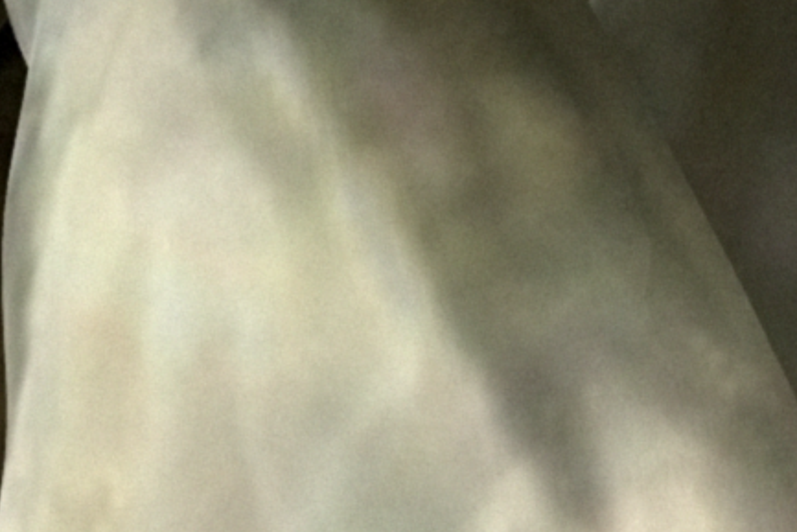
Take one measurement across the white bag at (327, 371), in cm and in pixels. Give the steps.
Real size ≈ 18.6 cm
Edges: (0, 498), (710, 225)
Size in the image = √((710 − 0)² + (498 − 225)²) = 761 px
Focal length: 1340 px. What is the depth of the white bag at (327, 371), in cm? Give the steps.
Distance from the camera = focal length × real size / size in the image = 1340 × 18.6 / 761 = 32.8 cm
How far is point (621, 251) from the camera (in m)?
0.301
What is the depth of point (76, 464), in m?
0.321
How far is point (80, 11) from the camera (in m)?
0.430
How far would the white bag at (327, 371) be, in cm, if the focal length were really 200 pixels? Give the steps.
Distance from the camera = focal length × real size / size in the image = 200 × 18.6 / 761 = 4.9 cm
